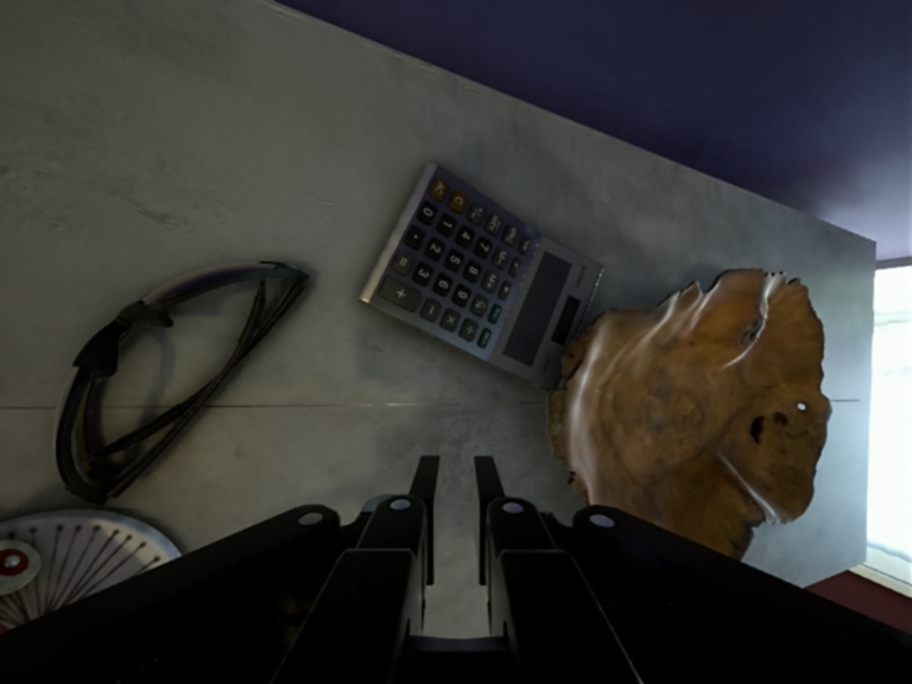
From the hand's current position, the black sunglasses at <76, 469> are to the left.
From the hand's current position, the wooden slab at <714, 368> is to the right.
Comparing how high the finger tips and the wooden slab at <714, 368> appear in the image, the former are lower.
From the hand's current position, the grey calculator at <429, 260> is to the left.
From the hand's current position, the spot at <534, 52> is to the right.
